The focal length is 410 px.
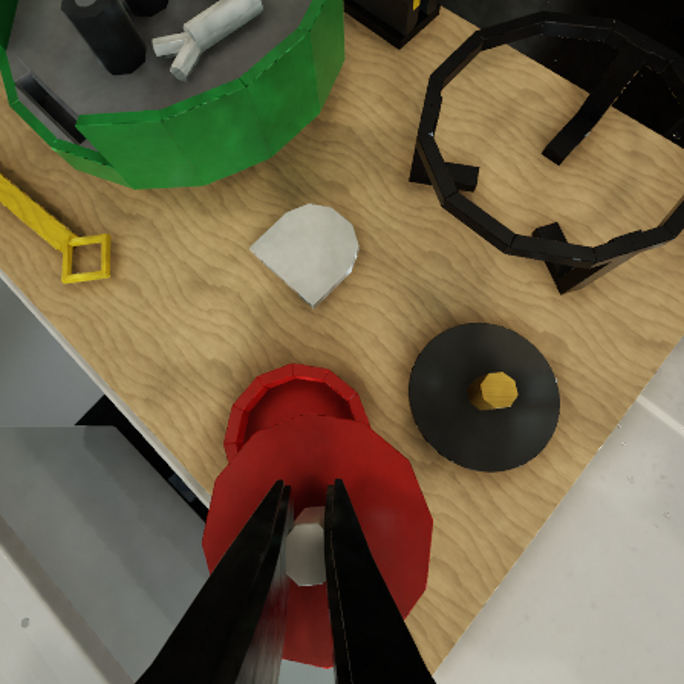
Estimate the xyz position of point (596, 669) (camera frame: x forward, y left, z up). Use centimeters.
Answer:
(17.3, -10.2, -13.1)

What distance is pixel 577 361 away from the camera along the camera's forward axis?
18.3 cm

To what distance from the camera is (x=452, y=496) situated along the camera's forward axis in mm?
174

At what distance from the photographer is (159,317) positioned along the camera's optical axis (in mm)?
196

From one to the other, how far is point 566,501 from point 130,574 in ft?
1.82

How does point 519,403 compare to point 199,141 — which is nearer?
point 199,141

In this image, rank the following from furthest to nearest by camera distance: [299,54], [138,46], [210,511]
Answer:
1. [138,46]
2. [299,54]
3. [210,511]

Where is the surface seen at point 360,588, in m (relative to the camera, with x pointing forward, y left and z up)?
(0.072, -0.003, -0.042)

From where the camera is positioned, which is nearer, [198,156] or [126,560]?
[198,156]

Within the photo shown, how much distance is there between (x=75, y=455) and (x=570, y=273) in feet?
2.43

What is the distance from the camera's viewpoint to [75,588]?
1.486ft

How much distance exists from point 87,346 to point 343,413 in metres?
0.13

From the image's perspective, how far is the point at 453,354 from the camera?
0.18m

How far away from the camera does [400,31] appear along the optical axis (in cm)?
21.5

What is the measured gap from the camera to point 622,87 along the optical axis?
0.18 metres

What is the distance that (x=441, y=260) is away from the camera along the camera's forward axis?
0.640 ft

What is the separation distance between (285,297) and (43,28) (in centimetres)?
16.7
